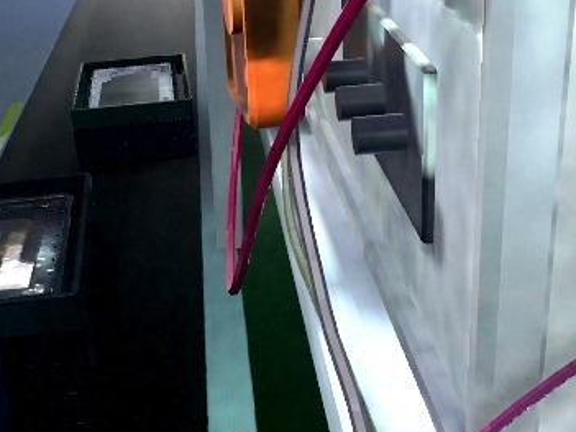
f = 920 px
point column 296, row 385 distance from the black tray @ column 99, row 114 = 0.77 m
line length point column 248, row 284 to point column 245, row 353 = 0.17 m
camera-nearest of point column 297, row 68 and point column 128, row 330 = point column 297, row 68
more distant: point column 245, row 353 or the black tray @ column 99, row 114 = the black tray @ column 99, row 114
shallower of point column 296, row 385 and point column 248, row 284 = point column 296, row 385
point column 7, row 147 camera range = 1.82 m
